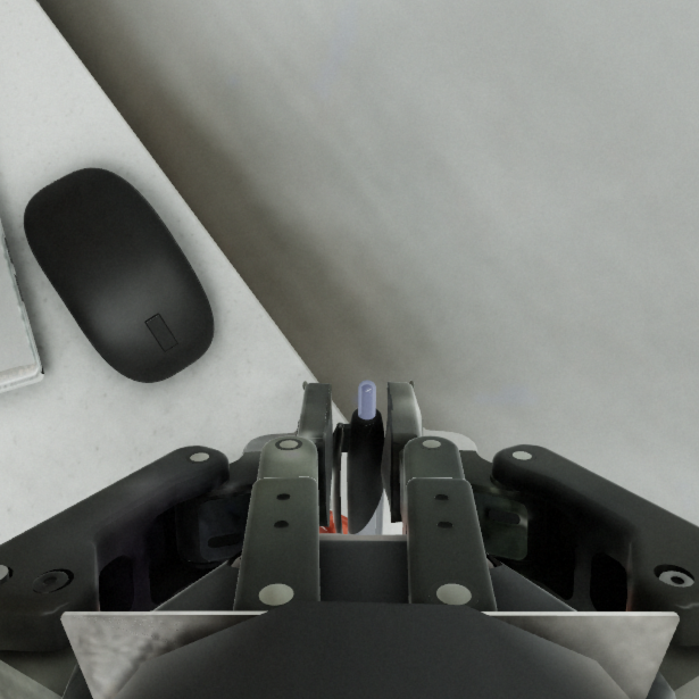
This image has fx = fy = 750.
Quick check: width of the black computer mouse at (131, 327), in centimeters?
It measures about 6.2 cm.
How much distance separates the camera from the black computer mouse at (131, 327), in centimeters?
The black computer mouse at (131, 327) sits about 36.4 cm away.
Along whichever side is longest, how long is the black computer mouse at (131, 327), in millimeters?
That's around 114 mm.
